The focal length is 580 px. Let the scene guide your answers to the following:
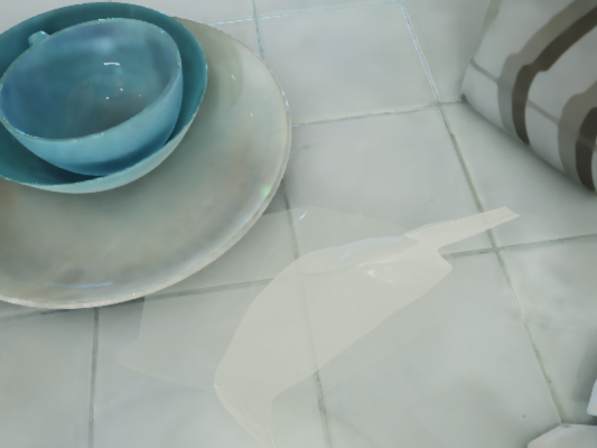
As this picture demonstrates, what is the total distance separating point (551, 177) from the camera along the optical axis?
0.352m

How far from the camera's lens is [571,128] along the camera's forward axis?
12.93 inches

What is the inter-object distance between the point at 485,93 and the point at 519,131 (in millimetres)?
31

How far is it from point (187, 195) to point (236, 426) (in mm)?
135

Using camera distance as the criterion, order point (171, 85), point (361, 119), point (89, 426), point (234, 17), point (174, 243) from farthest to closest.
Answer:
point (234, 17)
point (361, 119)
point (174, 243)
point (171, 85)
point (89, 426)

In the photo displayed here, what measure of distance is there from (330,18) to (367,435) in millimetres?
301

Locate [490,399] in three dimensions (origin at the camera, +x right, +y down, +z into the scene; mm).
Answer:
(92, 84, 282)

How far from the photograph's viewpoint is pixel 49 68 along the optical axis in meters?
0.344

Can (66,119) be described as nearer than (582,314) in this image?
No

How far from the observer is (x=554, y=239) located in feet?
1.082

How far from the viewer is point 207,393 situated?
0.285 meters

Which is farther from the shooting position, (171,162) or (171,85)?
(171,162)

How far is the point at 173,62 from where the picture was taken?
332mm

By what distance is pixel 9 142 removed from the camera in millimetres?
345

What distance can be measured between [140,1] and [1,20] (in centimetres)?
10.7

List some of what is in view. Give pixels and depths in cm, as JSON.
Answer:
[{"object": "translucent flat scrap", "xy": [316, 311], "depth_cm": 30.3}]

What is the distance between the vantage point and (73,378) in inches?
11.40

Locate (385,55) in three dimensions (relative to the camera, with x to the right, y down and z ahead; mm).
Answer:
(62, -119, 412)
